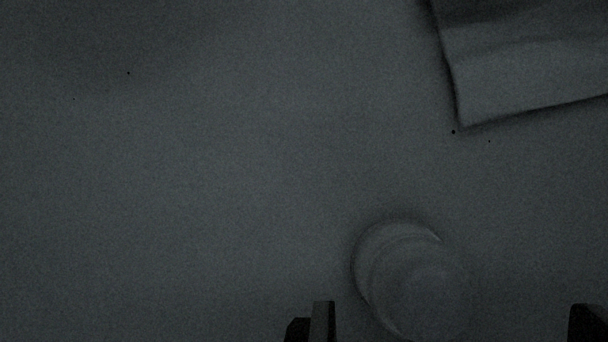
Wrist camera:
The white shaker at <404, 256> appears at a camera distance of 17.3 centimeters.
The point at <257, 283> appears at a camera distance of 23.6 centimeters.
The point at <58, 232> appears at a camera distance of 24.3 centimeters.
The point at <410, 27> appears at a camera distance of 23.6 centimeters.
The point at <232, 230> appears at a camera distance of 23.8 centimeters.
